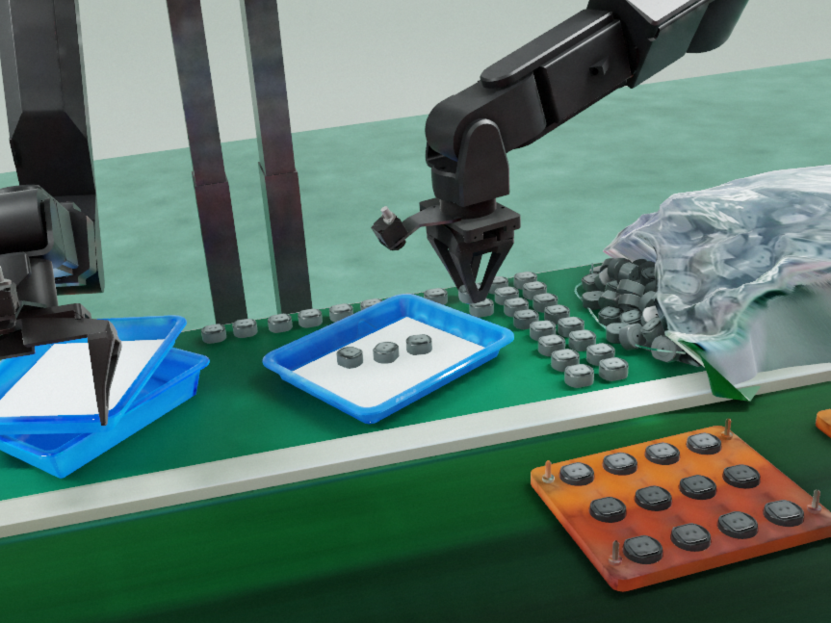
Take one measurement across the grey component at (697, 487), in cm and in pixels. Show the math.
True size ~ 2.9 cm
Opposite edges: (678, 487), (716, 487)
Size in the image = 716 - 678 = 38 px
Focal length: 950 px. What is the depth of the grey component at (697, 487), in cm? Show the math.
Distance = focal length * true size / size in the image = 950 * 2.9 / 38 = 72.5 cm
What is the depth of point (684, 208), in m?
1.02
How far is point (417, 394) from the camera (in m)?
0.93
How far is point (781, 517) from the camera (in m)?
0.72
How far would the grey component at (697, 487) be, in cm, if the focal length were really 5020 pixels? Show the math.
Distance = focal length * true size / size in the image = 5020 * 2.9 / 38 = 383.1 cm
